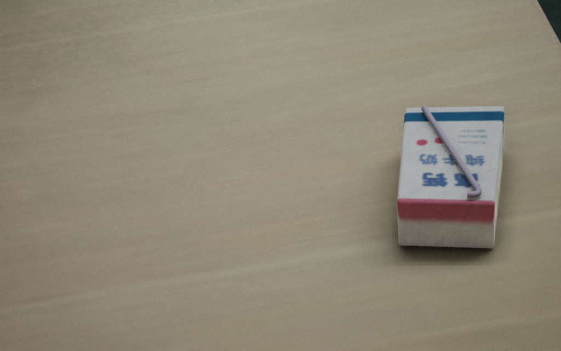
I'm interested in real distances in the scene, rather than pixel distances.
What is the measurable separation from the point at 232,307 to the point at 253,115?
19.0cm

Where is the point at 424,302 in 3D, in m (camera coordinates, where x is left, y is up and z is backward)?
(-0.088, -0.077, -0.997)

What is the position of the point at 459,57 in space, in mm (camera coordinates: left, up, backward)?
(-130, 85, -1184)

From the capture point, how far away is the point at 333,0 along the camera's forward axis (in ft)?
4.105

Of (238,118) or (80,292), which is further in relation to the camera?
(238,118)

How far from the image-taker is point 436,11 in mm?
1230

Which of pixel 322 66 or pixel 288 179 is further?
pixel 322 66

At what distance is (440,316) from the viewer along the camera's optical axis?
0.988 metres

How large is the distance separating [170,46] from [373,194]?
0.759 ft

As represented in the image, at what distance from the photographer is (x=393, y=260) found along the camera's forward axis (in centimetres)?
102.8

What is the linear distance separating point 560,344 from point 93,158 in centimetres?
35.4

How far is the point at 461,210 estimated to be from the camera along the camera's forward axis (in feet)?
3.314

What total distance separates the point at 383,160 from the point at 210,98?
14.4 cm

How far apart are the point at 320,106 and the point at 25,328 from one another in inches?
10.84

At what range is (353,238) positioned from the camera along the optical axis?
41.17 inches

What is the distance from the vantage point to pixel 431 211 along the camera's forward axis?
1.014 metres

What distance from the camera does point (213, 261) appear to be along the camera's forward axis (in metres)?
1.039

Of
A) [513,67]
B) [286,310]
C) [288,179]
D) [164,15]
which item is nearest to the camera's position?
[286,310]

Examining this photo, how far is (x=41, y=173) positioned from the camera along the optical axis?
112.0cm

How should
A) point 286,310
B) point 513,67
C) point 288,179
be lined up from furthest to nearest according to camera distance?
point 513,67 → point 288,179 → point 286,310

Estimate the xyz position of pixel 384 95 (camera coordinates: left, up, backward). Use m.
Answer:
(-0.073, 0.056, -1.157)

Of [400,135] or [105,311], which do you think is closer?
[105,311]

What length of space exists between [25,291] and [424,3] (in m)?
0.397
